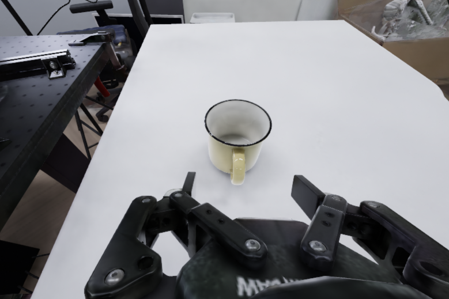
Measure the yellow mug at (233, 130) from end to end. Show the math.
Real span ≈ 11.7 cm
Opposite edges: (216, 167), (248, 100)
Apparent span = √((248 - 216)² + (167 - 100)²) = 74 px
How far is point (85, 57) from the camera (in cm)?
40.9
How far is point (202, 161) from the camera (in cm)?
31.5
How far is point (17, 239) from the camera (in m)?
0.904
